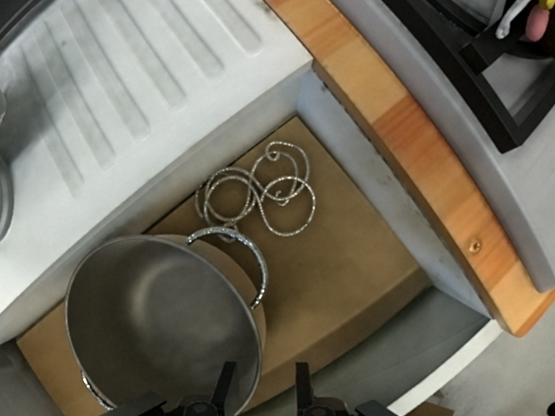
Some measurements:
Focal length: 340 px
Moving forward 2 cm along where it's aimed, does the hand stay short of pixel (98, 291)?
yep

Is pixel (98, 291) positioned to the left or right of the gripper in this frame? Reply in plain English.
Relative to the gripper, pixel (98, 291) is on the left.

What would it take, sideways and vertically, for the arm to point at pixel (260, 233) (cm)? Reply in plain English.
Before approaching pixel (260, 233), the arm must first move 0.8 cm left and 6.2 cm up.

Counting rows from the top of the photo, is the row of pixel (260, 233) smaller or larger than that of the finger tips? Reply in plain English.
The row number is smaller for pixel (260, 233).

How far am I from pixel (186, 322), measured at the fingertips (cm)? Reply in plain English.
From the end effector fingertips to pixel (186, 322) it is 9.0 cm.

